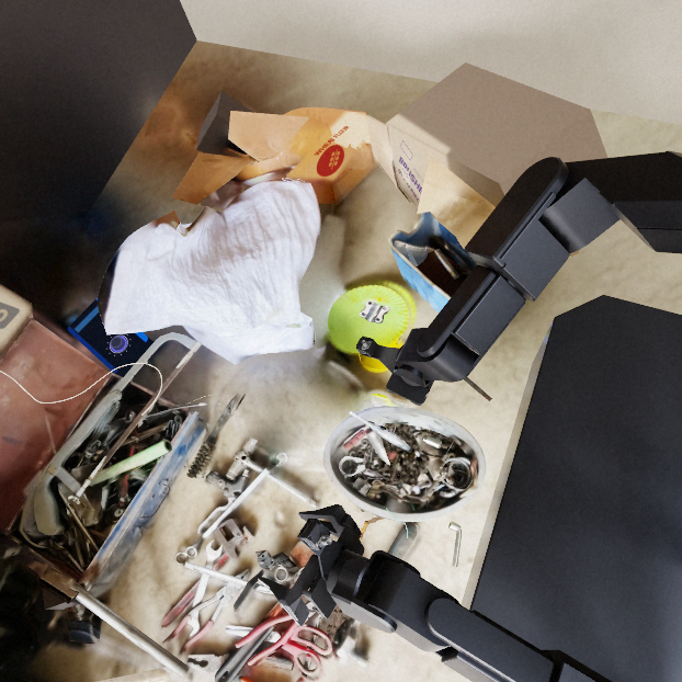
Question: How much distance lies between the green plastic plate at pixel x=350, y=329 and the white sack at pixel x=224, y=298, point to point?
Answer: 33.5 cm.

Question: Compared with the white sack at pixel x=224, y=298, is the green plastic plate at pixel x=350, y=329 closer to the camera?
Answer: No.

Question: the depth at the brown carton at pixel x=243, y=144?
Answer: 106.5 cm.

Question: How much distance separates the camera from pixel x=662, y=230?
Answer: 59.3 cm.

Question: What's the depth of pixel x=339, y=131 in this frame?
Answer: 118.1 cm.

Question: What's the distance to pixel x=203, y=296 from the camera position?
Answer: 95.7 cm.

